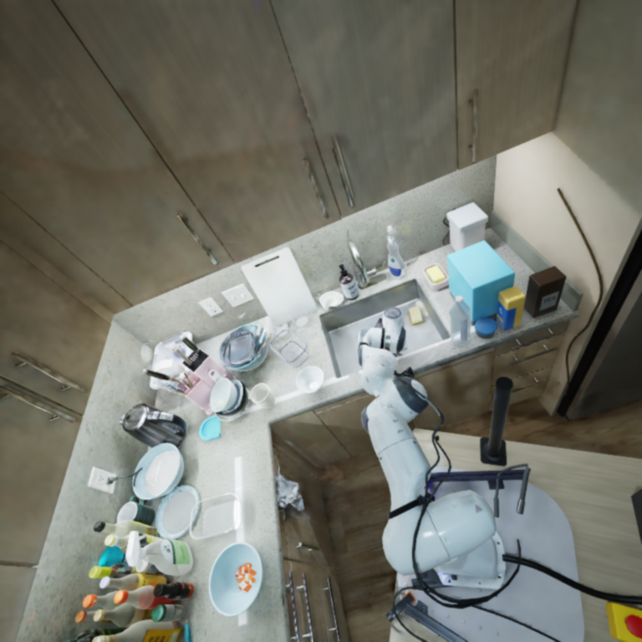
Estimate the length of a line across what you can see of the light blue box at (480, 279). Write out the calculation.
Physical size ≈ 26.8 cm
Edge pixels: (459, 250), (498, 305)
Apparent size = √((498 - 459)² + (305 - 250)²) = 67 px
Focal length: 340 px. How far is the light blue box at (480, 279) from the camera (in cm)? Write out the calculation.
Distance = focal length × physical size / apparent size = 340 × 26.8 / 67 = 136.0 cm
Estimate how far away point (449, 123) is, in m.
1.005
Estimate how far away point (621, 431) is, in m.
1.736
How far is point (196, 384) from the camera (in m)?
1.527
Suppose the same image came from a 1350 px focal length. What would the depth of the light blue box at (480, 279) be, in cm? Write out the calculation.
Distance = focal length × physical size / apparent size = 1350 × 26.8 / 67 = 540.0 cm
